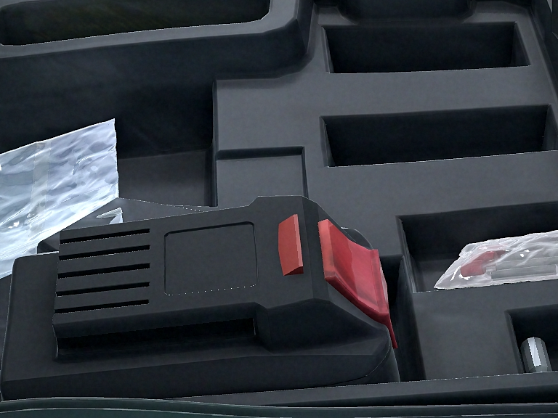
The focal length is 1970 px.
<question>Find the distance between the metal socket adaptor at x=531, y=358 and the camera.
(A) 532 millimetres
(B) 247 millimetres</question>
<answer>(A) 532 millimetres</answer>
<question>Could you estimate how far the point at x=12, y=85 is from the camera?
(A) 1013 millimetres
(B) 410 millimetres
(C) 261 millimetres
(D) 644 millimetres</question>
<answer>(D) 644 millimetres</answer>
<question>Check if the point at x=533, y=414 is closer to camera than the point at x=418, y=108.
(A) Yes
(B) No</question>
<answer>(A) Yes</answer>
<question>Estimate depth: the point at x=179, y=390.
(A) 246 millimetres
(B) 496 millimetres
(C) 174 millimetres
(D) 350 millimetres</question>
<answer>(B) 496 millimetres</answer>
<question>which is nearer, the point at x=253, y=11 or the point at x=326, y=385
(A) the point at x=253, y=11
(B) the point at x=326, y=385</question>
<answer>(B) the point at x=326, y=385</answer>
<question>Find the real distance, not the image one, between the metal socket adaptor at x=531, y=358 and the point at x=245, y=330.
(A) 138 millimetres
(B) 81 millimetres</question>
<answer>(B) 81 millimetres</answer>
